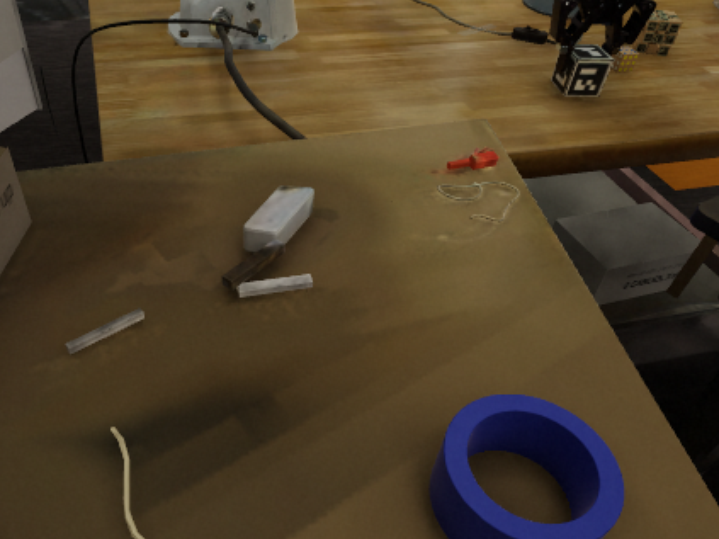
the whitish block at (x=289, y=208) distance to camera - 57.1 cm
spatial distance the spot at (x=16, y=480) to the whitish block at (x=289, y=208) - 31.6 cm
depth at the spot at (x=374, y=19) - 120.3 cm
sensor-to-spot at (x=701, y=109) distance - 102.8 cm
